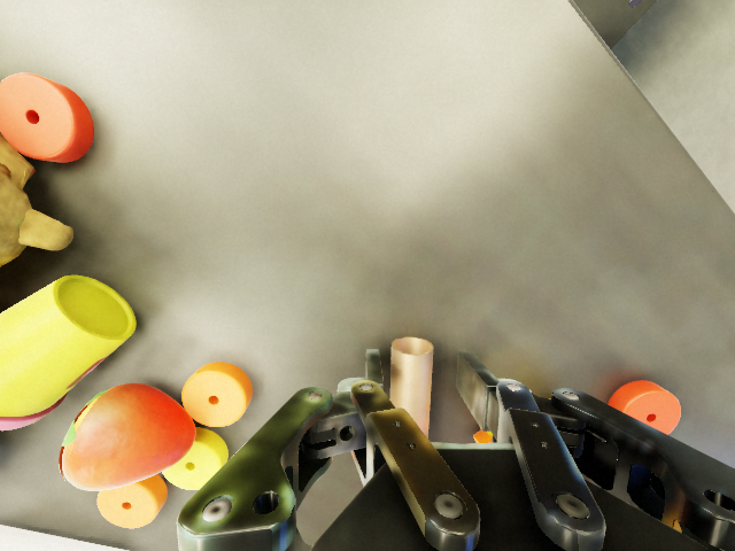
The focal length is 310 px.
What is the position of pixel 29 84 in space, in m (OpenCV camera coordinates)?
(-0.139, -0.079, 0.128)

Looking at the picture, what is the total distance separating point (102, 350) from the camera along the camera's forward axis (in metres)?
0.138

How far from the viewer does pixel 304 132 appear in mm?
145

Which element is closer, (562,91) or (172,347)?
(562,91)

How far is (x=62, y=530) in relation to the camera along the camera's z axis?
194 millimetres

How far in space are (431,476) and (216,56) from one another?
17.7 cm

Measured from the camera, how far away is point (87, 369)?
0.141 metres

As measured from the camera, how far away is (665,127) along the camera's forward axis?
5.82 inches

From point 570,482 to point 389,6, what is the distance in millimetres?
179

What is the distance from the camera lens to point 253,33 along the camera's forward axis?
13.5 cm

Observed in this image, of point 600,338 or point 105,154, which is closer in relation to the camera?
point 105,154

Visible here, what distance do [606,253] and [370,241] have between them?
0.123 metres

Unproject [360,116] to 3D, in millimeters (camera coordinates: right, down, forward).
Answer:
(-3, -74, 144)

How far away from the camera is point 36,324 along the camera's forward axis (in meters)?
0.123

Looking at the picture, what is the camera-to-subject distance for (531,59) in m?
0.140

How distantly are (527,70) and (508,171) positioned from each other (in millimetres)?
44

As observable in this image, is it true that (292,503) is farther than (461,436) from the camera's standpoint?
No

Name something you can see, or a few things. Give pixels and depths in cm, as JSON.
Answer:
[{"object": "yellow cylinder", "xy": [32, 344], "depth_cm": 12.3}, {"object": "red toy", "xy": [133, 444], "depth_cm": 13.8}, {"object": "red disc", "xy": [26, 114], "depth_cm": 13.0}]
